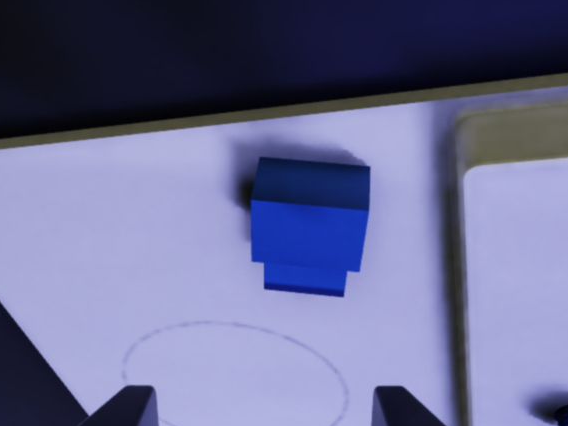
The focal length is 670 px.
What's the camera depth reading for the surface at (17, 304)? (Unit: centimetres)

around 16.8 cm

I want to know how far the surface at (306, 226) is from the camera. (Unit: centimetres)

around 12.0 cm

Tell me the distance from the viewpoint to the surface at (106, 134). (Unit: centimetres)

around 12.8 cm

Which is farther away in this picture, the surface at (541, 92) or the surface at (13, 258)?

the surface at (13, 258)

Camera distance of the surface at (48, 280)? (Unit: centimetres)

around 16.0 cm

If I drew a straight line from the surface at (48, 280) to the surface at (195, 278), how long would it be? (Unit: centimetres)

around 3.7 cm

